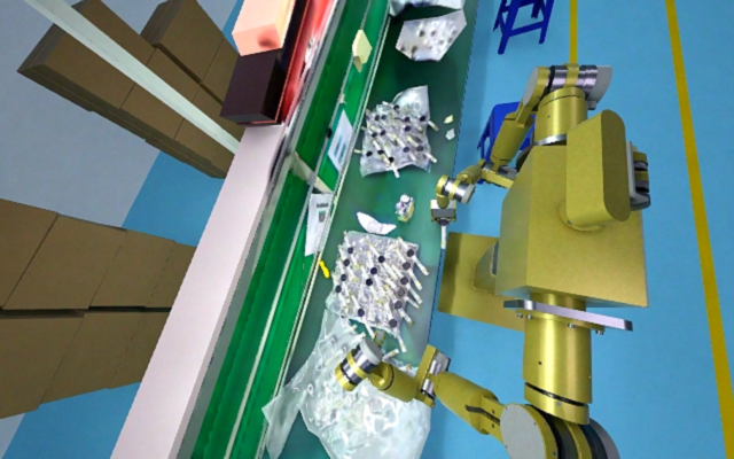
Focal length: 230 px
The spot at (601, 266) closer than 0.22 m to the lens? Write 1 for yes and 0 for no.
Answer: 0
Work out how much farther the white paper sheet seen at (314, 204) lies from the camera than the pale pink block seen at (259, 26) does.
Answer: 0.327 m
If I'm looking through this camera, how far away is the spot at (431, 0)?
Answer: 1.512 m
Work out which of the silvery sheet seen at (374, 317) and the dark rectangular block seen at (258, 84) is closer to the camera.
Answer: the dark rectangular block
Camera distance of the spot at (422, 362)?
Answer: 0.696 m
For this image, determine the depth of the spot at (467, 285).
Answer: 1.348 m
